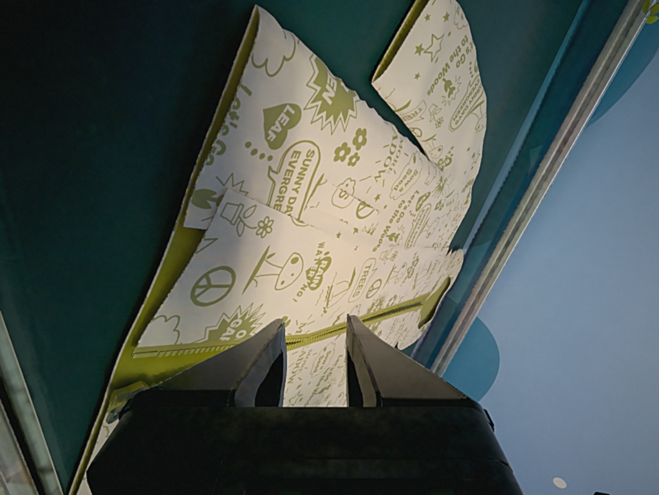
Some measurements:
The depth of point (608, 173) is 22 inches.
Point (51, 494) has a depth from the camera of 9 inches.
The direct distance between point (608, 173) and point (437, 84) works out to 18 inches.
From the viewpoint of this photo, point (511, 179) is 26 inches away.
